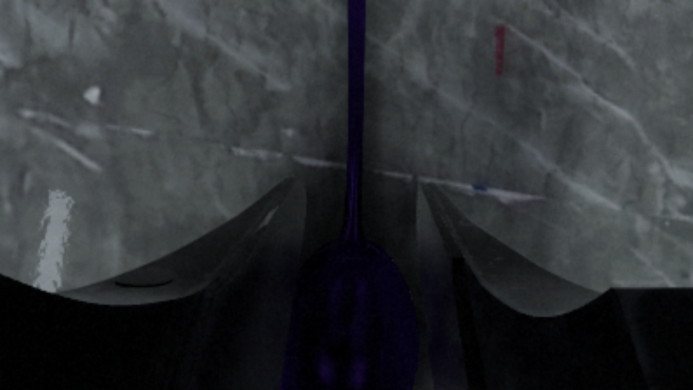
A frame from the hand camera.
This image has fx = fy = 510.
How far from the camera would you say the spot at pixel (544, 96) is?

Approximately 16.2 centimetres.

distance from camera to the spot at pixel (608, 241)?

Approximately 16.2 centimetres.

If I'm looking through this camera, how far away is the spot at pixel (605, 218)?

Approximately 16.2 centimetres.

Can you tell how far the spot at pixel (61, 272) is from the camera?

Approximately 16.6 centimetres.

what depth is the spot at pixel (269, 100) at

Approximately 16.4 centimetres.

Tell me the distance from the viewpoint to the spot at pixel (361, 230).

Approximately 15.2 centimetres.

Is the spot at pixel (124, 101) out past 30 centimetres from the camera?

No.

